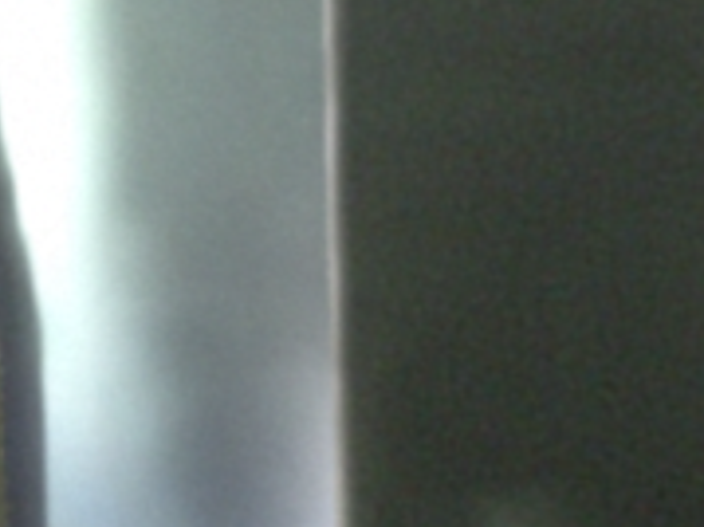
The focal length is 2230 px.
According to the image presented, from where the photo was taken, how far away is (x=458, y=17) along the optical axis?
0.06 meters

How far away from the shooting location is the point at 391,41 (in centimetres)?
5.5

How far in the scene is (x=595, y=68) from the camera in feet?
0.18

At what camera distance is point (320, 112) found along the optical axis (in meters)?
0.09

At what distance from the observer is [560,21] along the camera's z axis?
54 mm

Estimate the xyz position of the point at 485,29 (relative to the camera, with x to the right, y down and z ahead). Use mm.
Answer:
(3, -6, 55)

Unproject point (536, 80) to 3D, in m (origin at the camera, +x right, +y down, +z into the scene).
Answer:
(0.005, -0.004, 0.054)

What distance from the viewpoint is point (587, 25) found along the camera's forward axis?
54 mm

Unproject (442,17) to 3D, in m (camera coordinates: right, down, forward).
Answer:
(0.002, -0.006, 0.055)

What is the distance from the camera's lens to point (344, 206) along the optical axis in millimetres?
56

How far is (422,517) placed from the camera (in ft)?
0.18

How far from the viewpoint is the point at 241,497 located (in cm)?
9.6
